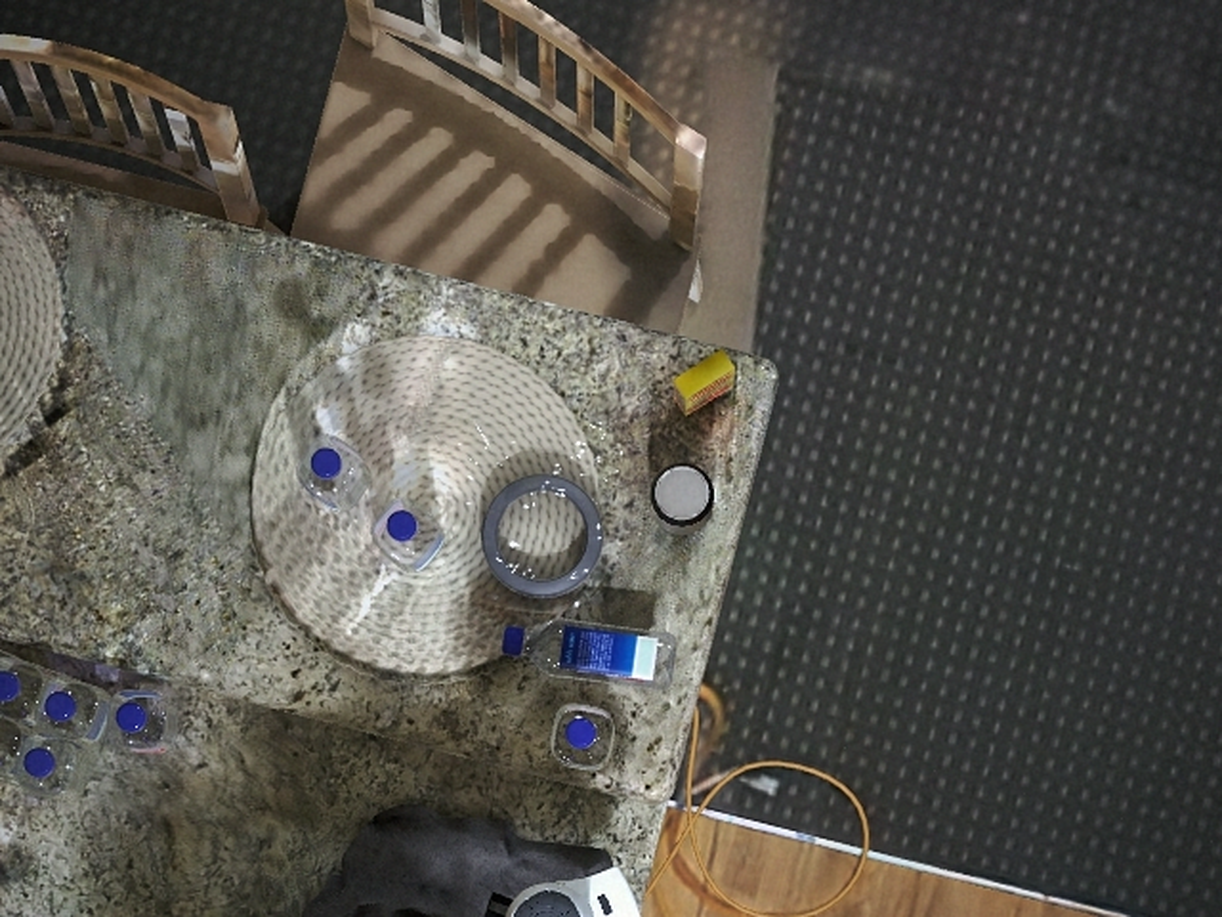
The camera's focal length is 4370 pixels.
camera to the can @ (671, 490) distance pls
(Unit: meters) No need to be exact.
Along the camera's viewing axis, the can @ (671, 490) is 4.5 metres out.
